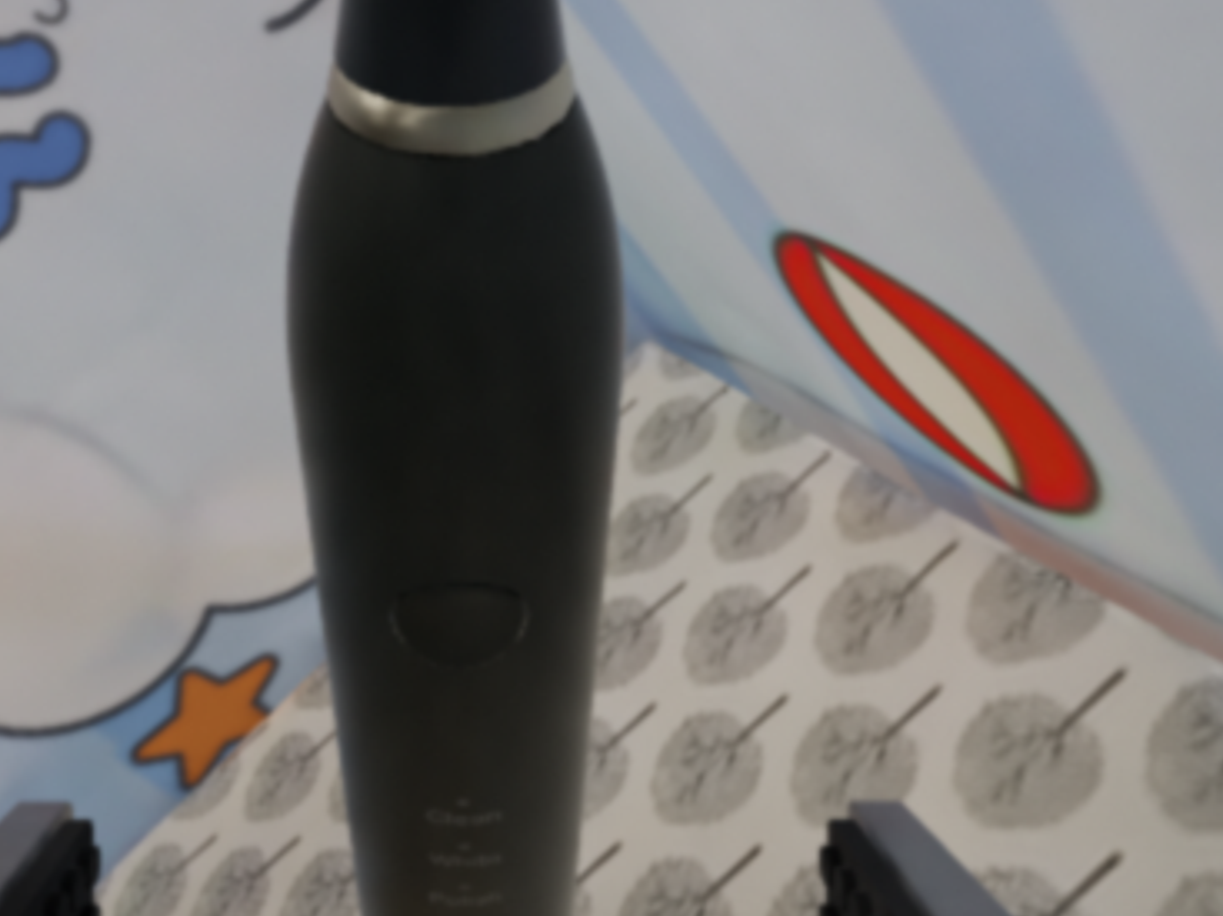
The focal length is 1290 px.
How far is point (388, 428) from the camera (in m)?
0.082
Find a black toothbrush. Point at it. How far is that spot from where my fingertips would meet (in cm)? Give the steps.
Where the fingertips would meet: at (460, 915), depth ≈ 10.9 cm
Black toothbrush: at (441, 501), depth ≈ 8.5 cm
Forward = object depth - fingertip depth = 8.5 - 10.9 = -2.4 cm
Right of the fingertips ≈ -0.1 cm
Down from the fingertips ≈ -3.8 cm
Total distance = √(forward² + right² + down²) = √((-2.4)² + (-0.1)² + (-3.8)²) = 4.5 cm
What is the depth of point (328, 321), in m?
0.080
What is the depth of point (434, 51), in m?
0.070
